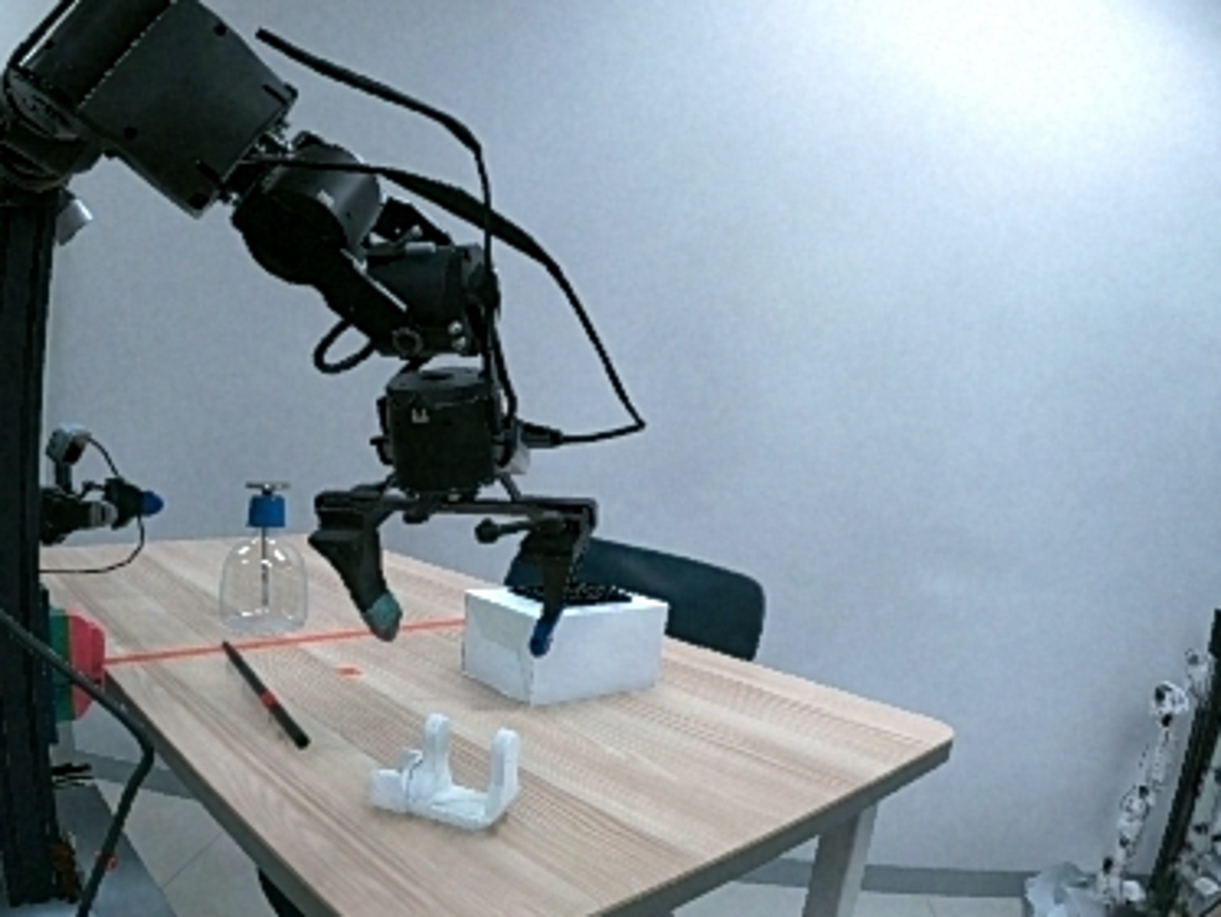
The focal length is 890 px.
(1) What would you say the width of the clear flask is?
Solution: 9.2 cm
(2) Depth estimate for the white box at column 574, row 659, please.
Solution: 76.5 cm
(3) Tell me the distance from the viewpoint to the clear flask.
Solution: 87.2 cm
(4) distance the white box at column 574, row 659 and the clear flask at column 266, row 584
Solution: 32.8 cm
